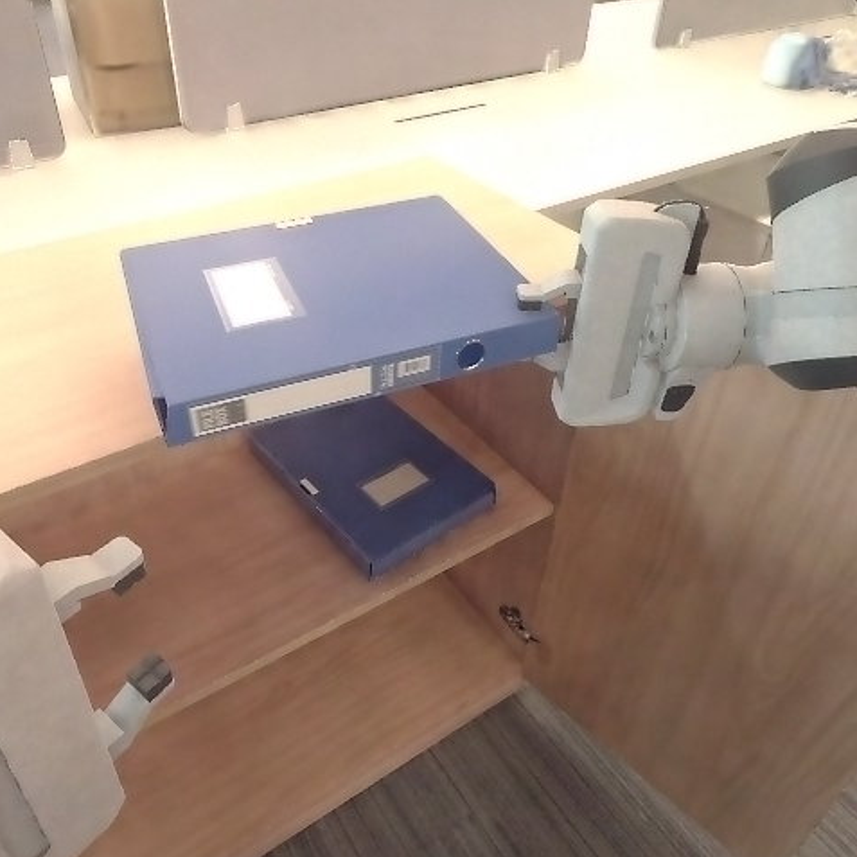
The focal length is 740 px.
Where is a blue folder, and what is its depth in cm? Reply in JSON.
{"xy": [385, 475], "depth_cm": 109.4}
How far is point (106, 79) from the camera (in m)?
1.577
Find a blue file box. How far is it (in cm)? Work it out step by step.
Position in the image: (232, 311)
Edges: (140, 349), (510, 264)
Span in pixels = √((510 - 140)² + (349 - 264)²) = 380 px
True span ≈ 31.5 cm
Depth = focal length · true span / span in pixels = 740 · 31.5 / 380 = 61.3 cm
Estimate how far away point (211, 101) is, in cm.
161.7
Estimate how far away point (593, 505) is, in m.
1.031
